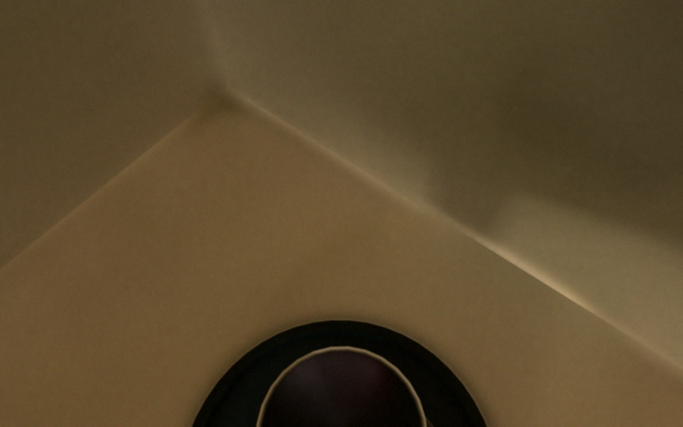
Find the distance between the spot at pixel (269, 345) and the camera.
Approximately 156 mm.
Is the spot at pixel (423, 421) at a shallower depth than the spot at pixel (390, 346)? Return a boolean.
True
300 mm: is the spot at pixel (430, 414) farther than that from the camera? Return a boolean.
False
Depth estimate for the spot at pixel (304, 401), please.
Approximately 63 mm.
